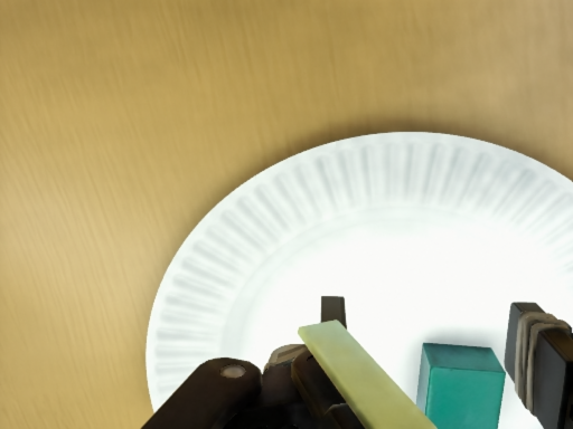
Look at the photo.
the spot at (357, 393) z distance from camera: 9.6 centimetres.
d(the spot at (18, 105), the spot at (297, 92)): 12.6 centimetres.
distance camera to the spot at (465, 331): 25.7 centimetres.
